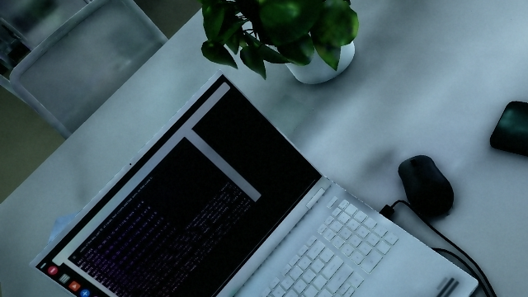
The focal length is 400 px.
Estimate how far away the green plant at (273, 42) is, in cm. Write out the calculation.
True size ≈ 23.0 cm
Edge pixels: (204, 42), (352, 42)
Size in the image = 352 - 204 = 148 px
Distance from the camera = focal length * true size / size in the image = 400 * 23.0 / 148 = 62.2 cm
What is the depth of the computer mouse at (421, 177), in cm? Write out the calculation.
True size ≈ 9.1 cm
Edge pixels: (411, 157), (440, 214)
Size in the image = sqrt((440 - 411)^2 + (214 - 157)^2) = 64 px
Distance from the camera = focal length * true size / size in the image = 400 * 9.1 / 64 = 56.9 cm
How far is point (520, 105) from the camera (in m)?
0.560
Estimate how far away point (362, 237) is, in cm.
54.8
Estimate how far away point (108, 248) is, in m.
0.530
